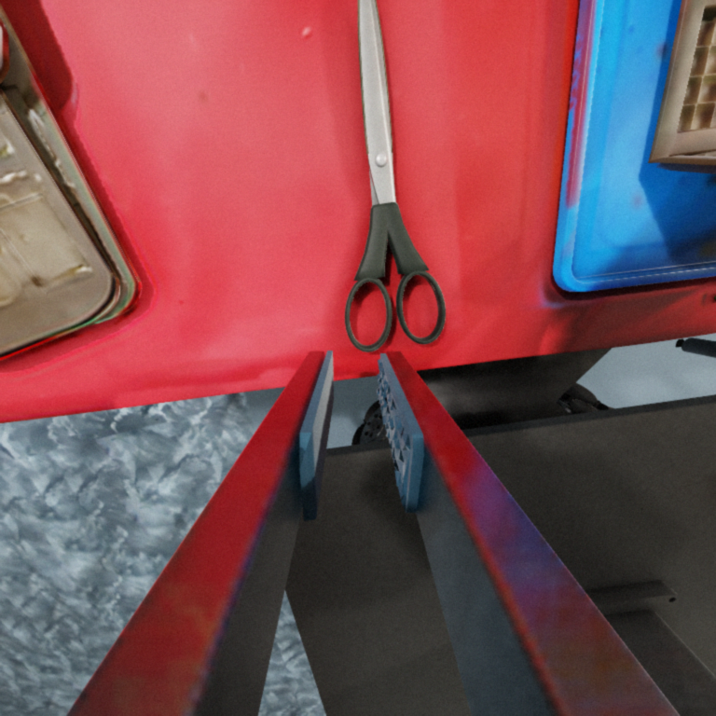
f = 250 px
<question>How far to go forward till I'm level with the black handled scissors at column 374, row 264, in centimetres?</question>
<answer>The black handled scissors at column 374, row 264: 3.2 cm.</answer>
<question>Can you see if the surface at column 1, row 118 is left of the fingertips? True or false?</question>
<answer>true</answer>
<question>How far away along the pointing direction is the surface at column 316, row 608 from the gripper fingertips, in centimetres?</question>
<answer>Estimated 6.7 cm.</answer>
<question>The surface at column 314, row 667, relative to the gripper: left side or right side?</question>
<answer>Left, as far as I can tell.</answer>
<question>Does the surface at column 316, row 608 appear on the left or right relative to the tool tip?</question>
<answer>Hmm, left.</answer>
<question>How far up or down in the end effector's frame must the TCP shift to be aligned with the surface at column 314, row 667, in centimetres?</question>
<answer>The up/down move of the end effector in its own frame that lines it up with the surface at column 314, row 667 is 36.5 cm down.</answer>
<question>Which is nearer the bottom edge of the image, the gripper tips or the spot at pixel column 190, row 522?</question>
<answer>The spot at pixel column 190, row 522 is nearer the bottom of the image than the gripper tips.</answer>
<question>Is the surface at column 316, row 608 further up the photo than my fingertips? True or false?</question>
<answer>False.</answer>
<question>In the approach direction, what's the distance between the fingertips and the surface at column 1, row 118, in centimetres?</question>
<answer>About 3.0 cm, forward only.</answer>
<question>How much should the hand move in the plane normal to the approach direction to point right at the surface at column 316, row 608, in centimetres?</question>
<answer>It's 3.8 cm left and 26.9 cm down in the gripper's frame.</answer>
